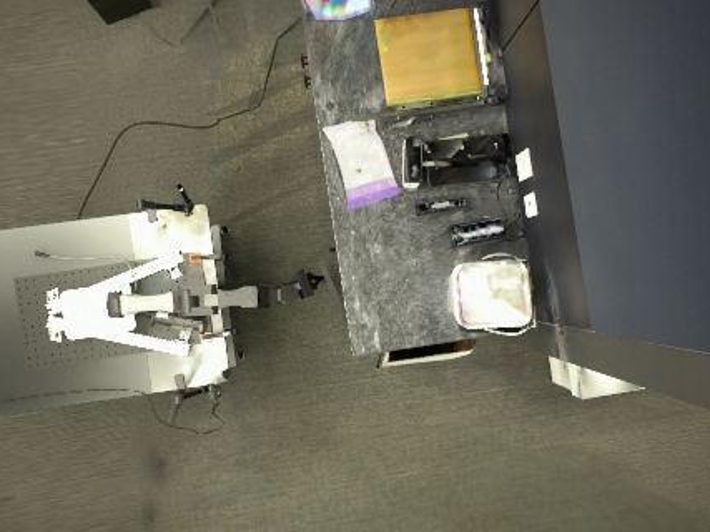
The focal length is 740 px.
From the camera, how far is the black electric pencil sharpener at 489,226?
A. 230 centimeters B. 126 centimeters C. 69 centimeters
A
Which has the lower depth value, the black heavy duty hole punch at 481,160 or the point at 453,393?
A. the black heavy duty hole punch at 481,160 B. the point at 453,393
A
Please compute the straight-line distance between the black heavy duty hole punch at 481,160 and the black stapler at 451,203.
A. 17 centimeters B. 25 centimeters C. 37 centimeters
A
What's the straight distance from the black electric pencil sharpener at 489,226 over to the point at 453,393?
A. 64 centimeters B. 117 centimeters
B
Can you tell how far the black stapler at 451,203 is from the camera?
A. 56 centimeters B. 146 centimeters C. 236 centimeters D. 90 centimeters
C
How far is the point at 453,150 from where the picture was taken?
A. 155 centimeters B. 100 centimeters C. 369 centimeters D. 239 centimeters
D
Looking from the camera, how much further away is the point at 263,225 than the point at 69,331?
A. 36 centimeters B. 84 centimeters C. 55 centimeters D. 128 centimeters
B
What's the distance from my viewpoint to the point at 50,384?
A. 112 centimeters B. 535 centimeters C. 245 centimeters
C
